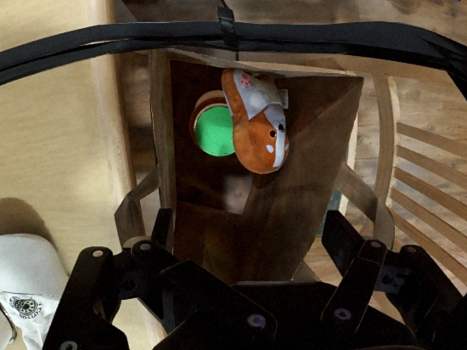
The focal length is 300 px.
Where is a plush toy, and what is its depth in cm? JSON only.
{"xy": [251, 93], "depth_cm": 33.6}
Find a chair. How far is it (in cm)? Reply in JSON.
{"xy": [389, 99], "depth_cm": 45.9}
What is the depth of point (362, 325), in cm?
7.7
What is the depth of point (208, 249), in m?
0.393
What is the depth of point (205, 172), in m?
0.627
